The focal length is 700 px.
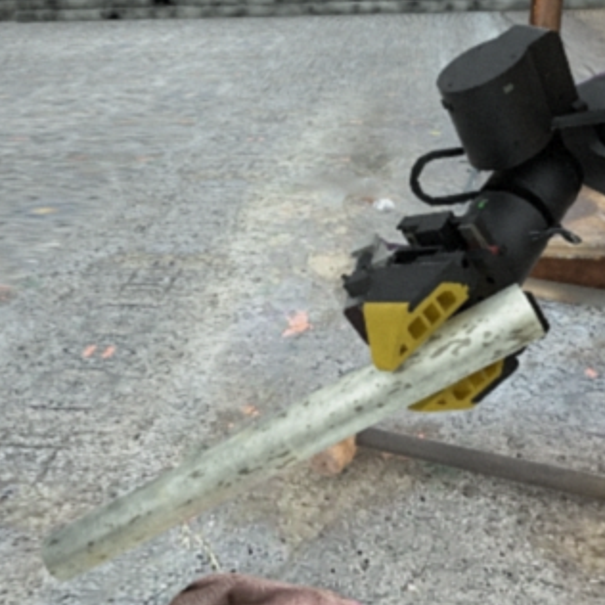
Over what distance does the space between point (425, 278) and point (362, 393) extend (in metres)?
0.075

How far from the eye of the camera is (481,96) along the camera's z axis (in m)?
0.417

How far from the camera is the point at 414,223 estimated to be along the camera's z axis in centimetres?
43.6

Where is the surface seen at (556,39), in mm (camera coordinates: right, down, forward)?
(148, -153, 421)

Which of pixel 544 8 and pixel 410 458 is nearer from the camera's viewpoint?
pixel 410 458

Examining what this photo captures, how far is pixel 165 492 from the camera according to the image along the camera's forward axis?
433 millimetres

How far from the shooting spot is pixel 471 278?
1.316 ft

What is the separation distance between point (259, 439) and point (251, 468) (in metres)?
0.018

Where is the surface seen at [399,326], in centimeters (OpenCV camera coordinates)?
(5.4, 1.4, 38.8)

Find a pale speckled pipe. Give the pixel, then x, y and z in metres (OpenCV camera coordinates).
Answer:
(364, 399), at (0.036, 0.056, 0.402)

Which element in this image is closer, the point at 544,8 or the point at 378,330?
the point at 378,330

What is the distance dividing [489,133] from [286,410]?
0.208m

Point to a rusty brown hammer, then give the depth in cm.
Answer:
(602,483), 61.1 cm

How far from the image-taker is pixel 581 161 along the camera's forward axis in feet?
1.549

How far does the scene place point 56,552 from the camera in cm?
45.2

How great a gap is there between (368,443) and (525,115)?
0.362 metres

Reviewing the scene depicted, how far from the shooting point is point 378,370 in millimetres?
404

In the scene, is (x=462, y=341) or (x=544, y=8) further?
(x=544, y=8)

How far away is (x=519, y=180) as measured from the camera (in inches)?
17.82
